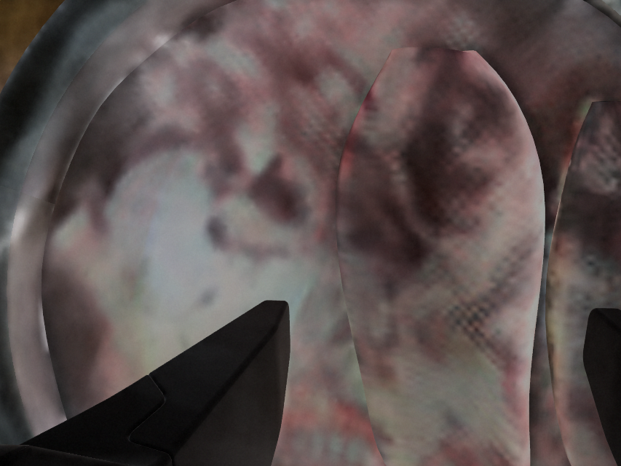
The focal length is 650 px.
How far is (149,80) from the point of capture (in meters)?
0.142

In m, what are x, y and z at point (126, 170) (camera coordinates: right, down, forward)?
(-0.039, -0.013, 0.140)

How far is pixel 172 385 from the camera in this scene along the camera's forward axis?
0.075 meters

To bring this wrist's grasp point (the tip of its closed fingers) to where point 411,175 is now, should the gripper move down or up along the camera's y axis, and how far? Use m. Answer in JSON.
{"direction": "up", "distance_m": 0.028}

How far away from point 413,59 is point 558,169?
0.039 meters

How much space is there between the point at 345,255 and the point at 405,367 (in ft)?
0.084

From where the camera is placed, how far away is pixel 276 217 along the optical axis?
5.47 inches

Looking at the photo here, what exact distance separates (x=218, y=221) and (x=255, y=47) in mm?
38

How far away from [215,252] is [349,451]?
51 millimetres

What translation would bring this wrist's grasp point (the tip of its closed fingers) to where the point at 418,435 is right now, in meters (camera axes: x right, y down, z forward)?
(0.001, 0.024, 0.022)

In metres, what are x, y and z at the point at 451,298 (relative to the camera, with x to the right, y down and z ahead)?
(0.026, 0.012, 0.122)

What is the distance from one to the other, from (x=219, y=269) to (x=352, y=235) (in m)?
0.029

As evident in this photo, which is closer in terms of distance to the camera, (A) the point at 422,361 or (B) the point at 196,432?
(B) the point at 196,432

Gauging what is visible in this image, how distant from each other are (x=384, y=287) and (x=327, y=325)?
17mm

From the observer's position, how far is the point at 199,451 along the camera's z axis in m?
0.068

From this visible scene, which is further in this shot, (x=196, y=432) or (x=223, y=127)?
(x=223, y=127)

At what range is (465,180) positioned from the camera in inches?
4.68

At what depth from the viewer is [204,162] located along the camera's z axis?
0.456ft

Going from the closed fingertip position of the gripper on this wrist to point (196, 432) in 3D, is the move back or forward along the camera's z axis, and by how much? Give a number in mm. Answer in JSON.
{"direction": "back", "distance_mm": 44}

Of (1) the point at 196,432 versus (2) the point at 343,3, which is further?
(2) the point at 343,3

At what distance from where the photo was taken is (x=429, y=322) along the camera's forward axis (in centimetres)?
12.5

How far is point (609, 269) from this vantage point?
12.0cm

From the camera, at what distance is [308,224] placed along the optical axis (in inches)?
5.47

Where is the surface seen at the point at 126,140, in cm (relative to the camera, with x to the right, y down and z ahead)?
(-3.9, -2.0, 14.1)

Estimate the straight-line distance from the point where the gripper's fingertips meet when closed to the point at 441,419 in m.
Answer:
0.028
